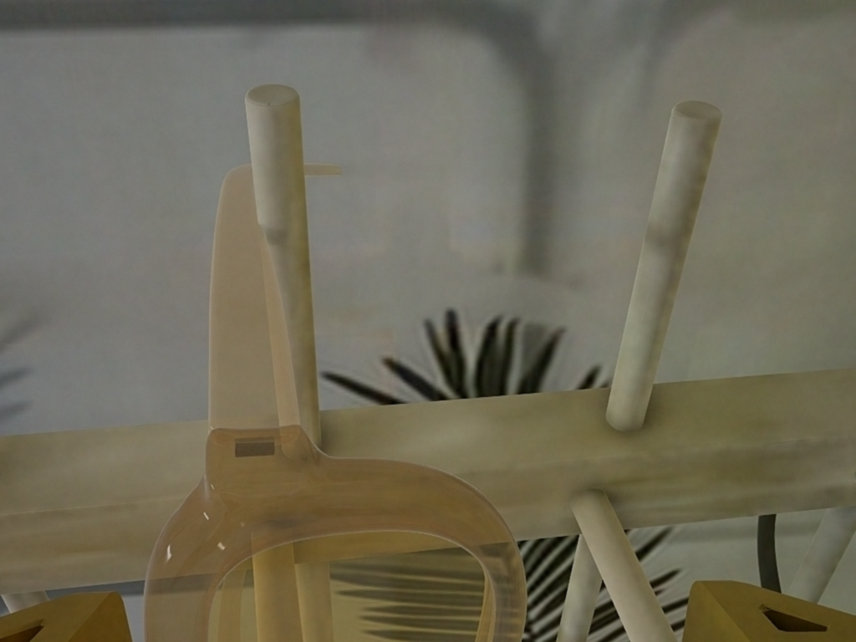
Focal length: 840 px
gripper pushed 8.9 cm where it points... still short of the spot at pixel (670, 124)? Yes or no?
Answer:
No
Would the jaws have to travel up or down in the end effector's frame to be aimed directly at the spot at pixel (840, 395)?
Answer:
Move the gripper down.
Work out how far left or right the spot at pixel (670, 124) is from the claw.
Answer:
Something like 4.1 cm to the right.
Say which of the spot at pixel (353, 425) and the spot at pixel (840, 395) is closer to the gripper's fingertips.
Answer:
That's the spot at pixel (353, 425).
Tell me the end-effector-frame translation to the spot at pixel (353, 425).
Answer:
Go 1.2 cm to the left, 2.4 cm down and 7.2 cm forward.
